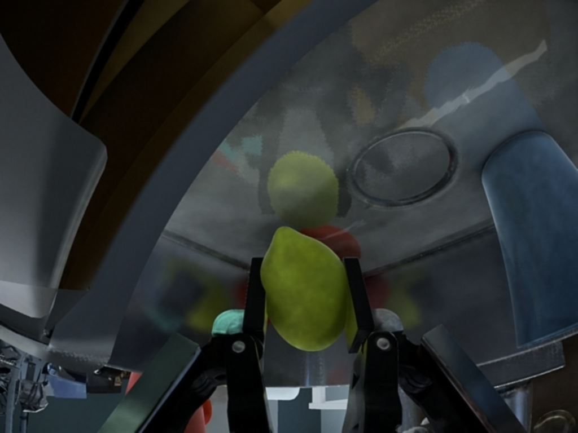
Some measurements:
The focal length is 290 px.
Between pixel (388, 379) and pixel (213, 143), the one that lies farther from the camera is pixel (388, 379).
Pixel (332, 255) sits 11.3 cm from the camera.
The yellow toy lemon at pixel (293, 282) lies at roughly 10.0 cm from the camera.
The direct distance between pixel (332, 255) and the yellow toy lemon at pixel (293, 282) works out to 2.2 cm.
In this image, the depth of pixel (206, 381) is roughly 8.6 cm.
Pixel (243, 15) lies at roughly 35.7 cm from the camera.
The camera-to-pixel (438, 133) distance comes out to 8.2 cm.
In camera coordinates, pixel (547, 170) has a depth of 6.5 cm.
